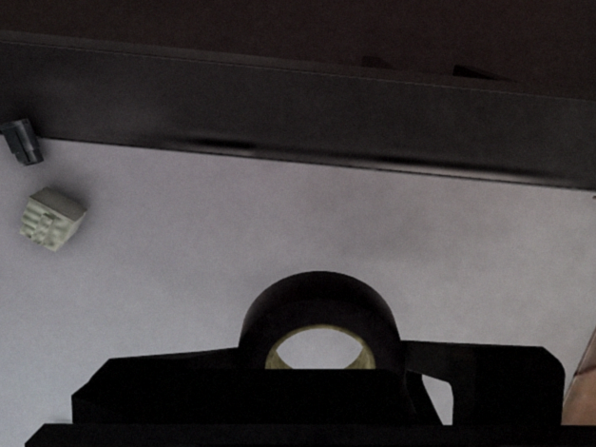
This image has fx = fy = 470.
(1) Of the two, the black tape roll near (x=307, y=299) and the loose black plug near (x=28, y=146), which one is farther back?
Solution: The loose black plug.
(2) Length of the straight line joining the black tape roll near (x=307, y=299) and the point at (x=508, y=150) (centimeters)?
Solution: 11.2 centimeters.
(3) From this vantage point, how far off is the point at (x=384, y=347) (centimeters)?
Solution: 16.5 centimeters.
(4) Quick one: the point at (x=110, y=376) or the point at (x=383, y=107), which is farther out from the camera?
Solution: The point at (x=383, y=107).
(5) Please determine whether the point at (x=533, y=438) is closer to the camera than the point at (x=506, y=87). Reply YES or NO.
Solution: YES.
(6) How far back from the lens is the point at (x=407, y=151) (centimeters)?
Solution: 20.1 centimeters.
(7) Would you say the point at (x=508, y=150) sits under 40 centimeters away from the camera? Reply YES or NO.
Solution: YES.
